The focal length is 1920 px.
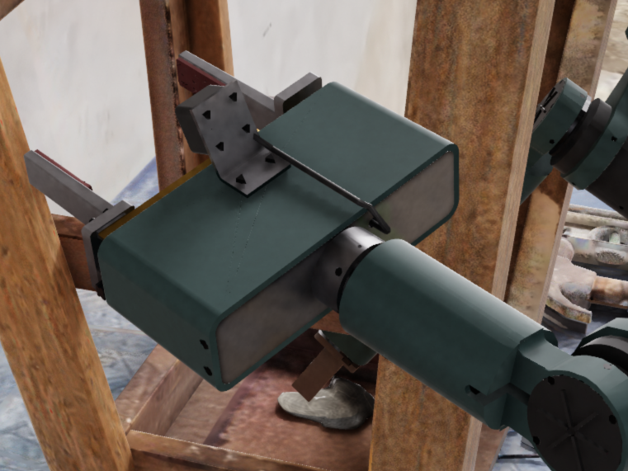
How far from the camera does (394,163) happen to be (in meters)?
0.85

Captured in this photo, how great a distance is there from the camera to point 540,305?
1449 mm

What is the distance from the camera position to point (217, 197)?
33.13 inches

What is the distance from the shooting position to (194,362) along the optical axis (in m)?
0.81

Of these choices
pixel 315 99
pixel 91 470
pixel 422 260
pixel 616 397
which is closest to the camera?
pixel 616 397

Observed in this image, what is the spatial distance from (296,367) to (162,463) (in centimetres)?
20.6

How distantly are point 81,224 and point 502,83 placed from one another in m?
0.33

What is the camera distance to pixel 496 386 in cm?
76.9

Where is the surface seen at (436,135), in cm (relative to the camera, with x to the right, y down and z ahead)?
(5.5, -4.5, 86.3)

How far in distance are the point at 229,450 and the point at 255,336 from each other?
52.7 cm

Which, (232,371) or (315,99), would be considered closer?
(232,371)

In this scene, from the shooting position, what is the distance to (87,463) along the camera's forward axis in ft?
4.32

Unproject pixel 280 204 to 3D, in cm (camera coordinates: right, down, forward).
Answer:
(-1.4, -1.4, 83.5)

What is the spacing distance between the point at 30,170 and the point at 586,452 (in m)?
0.30

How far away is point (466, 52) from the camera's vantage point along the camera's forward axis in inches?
40.47

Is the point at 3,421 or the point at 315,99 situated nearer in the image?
the point at 315,99

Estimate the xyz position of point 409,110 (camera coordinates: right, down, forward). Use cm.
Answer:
(5.3, -6.9, 106.2)

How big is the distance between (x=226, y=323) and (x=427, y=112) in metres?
0.30

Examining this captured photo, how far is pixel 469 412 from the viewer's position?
782 millimetres

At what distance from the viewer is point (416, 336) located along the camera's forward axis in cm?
78.6

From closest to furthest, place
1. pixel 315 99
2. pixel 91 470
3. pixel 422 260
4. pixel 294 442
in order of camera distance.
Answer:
pixel 422 260 < pixel 315 99 < pixel 91 470 < pixel 294 442

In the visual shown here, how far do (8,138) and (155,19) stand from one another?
0.31 metres
